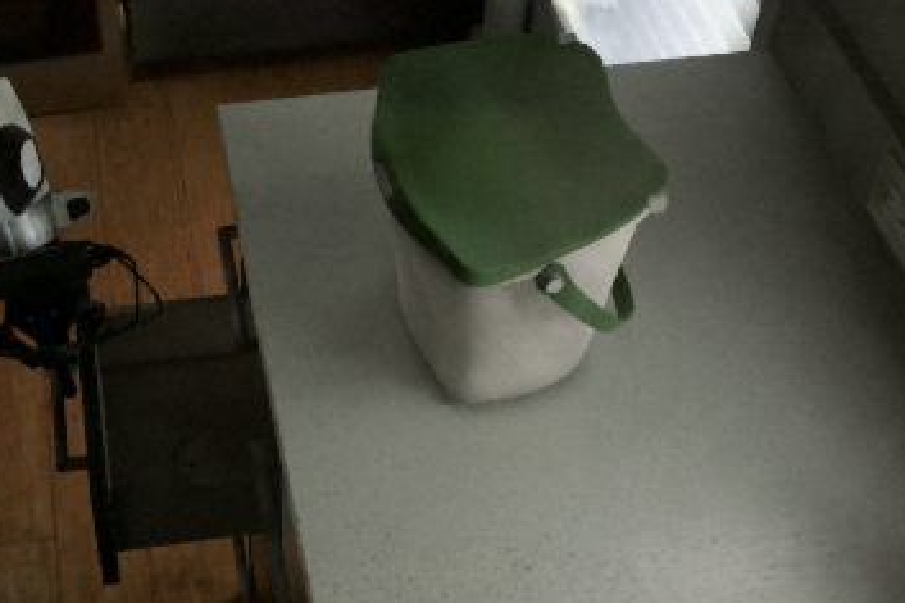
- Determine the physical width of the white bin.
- 0.8 feet.
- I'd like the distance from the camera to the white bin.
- 4.2 feet.
